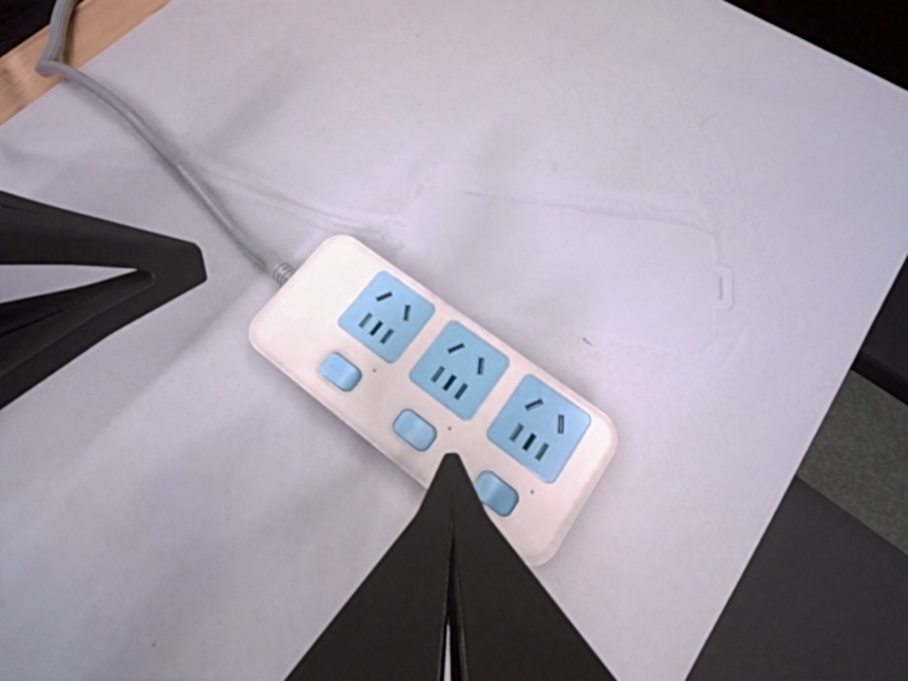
| sideways and up-down TCP shift to the white power strip @ (528, 476) (m; count right and up as positive) | 0.031, -0.023 |
| the point at (408, 333) offset from gripper (L/R) (m; positive means right) | -0.020 |
| jaw tip to the point at (28, 74) distance (m) | 0.432 |
| the white power strip @ (528, 476) depth from viewpoint (m) | 0.130 |
| the point at (544, 389) L/R of the gripper | right |
